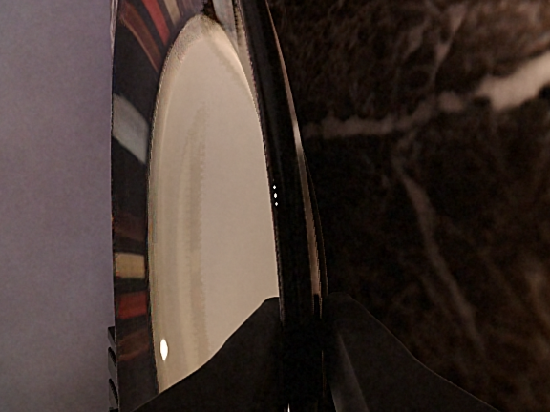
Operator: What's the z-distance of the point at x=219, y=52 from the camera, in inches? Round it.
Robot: 6
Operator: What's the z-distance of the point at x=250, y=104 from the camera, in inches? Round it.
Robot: 5
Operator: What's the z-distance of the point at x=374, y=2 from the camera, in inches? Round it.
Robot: 4
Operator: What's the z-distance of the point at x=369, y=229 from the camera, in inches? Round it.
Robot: 5
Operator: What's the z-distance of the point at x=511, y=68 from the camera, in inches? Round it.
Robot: 3
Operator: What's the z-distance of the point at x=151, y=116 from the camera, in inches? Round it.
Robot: 9
